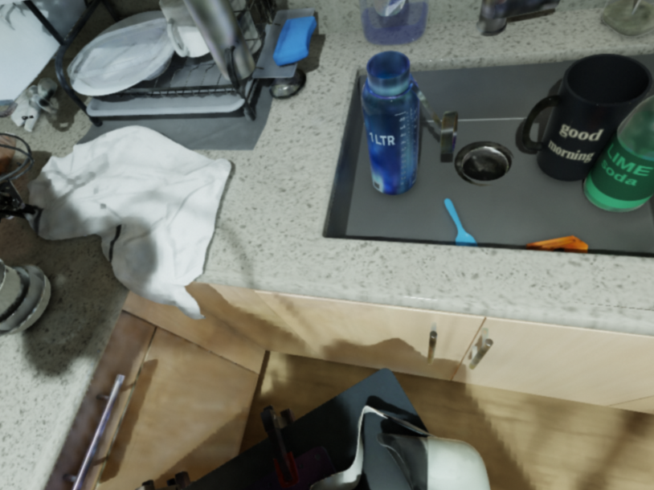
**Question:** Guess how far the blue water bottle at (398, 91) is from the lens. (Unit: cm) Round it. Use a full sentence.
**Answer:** In camera coordinates, the blue water bottle at (398, 91) has a depth of 58 centimetres.

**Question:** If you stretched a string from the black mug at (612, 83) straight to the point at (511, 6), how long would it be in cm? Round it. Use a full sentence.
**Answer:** The straight-line distance between the black mug at (612, 83) and the point at (511, 6) is 22 centimetres.

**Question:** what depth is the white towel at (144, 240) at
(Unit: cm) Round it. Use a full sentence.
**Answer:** The camera is separated from the white towel at (144, 240) by 64 centimetres.

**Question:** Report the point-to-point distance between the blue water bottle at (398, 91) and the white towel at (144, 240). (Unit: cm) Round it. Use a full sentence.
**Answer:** Measured point to point, the blue water bottle at (398, 91) and the white towel at (144, 240) are 48 centimetres apart.

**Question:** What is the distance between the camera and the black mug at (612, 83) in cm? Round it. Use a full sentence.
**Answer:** Measured from the camera, the black mug at (612, 83) is 64 centimetres away.

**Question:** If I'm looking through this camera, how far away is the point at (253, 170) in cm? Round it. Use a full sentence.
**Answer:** The point at (253, 170) lies at roughly 69 centimetres from the camera.

